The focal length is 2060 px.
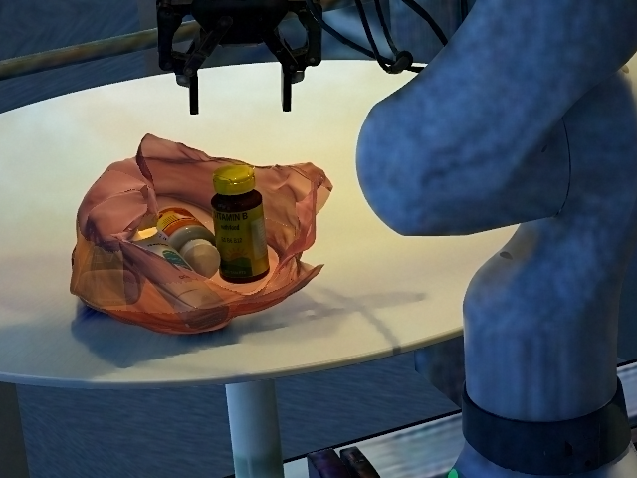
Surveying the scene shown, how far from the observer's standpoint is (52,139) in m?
2.45

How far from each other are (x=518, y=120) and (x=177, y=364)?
0.60 metres

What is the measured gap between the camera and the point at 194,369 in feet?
6.03

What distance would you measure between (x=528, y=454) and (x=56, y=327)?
63.0cm

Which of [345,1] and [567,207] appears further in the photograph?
[345,1]

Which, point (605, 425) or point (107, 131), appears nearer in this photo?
point (605, 425)

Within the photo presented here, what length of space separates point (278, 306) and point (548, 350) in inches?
21.40

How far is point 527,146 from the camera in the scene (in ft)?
4.43

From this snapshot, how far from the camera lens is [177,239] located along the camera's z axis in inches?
78.38

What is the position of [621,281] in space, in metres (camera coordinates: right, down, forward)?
(0.214, 0.030, 1.462)

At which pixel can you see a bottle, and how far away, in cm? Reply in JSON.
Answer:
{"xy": [245, 264], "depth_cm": 198.4}

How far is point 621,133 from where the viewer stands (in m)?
1.40

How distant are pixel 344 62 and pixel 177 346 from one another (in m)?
0.82

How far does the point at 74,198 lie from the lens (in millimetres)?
2263

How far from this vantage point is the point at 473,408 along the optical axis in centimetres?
149.6

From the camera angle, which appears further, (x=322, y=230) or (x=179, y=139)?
(x=179, y=139)

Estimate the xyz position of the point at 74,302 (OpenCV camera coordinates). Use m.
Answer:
(-0.237, 0.061, 2.002)

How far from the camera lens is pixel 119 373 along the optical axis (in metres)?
1.84
